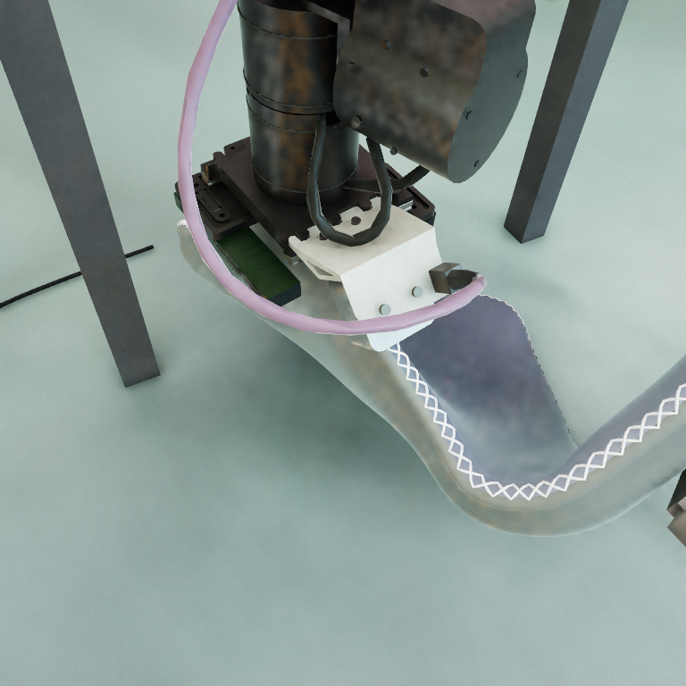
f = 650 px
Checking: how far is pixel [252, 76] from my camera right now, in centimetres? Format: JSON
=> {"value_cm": 29.7}
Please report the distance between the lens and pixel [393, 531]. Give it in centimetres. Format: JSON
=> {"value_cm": 65.6}
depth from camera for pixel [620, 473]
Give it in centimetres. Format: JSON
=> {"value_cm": 35.8}
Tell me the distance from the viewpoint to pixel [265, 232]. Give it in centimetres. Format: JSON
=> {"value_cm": 44.2}
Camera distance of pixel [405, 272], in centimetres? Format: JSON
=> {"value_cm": 31.7}
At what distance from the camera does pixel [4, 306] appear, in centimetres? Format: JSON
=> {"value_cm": 82.5}
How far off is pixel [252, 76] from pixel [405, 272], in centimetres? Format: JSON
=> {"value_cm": 11.5}
